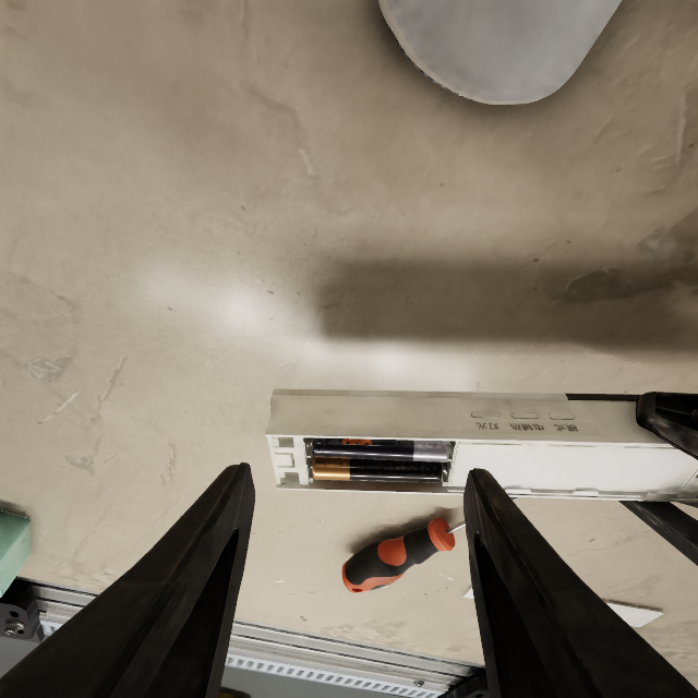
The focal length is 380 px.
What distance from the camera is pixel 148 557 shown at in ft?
0.223

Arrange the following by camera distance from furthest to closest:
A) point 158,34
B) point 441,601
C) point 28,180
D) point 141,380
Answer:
1. point 441,601
2. point 141,380
3. point 28,180
4. point 158,34

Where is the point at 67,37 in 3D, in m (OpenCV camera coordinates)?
(-0.081, -0.090, 0.110)

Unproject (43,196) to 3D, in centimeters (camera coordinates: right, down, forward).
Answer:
(-10.9, -5.4, 13.6)

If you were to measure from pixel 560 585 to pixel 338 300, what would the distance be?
0.115 metres

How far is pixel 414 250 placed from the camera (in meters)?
0.141

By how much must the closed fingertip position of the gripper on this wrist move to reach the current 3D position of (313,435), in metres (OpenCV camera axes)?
(-0.013, -0.010, 0.017)

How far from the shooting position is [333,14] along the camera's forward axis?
0.343ft

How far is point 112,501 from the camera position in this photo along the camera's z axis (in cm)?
24.4

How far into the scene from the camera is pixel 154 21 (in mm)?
107

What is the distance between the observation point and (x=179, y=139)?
124 mm

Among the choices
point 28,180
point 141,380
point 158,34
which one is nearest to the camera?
point 158,34

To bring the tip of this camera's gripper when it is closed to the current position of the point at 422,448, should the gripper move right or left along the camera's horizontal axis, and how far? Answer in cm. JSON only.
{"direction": "right", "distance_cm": 2.1}

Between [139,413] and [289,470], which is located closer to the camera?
[289,470]

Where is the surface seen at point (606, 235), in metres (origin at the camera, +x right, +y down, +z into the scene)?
(0.090, -0.040, 0.134)

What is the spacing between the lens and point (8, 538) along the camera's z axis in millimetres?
246

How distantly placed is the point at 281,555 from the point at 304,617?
0.343ft

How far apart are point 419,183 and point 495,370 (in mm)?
88

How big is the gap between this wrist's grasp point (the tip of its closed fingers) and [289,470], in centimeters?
3.7

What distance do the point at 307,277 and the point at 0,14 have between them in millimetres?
113

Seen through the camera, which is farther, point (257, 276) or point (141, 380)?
point (141, 380)

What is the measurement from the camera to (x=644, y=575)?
0.264m

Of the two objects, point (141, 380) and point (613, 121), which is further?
point (141, 380)

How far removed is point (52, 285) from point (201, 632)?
14.5 cm

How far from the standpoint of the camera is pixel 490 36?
0.090 m

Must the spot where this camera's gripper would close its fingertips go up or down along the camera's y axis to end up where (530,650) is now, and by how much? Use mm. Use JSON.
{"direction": "down", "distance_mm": 25}

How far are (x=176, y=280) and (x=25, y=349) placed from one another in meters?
0.088
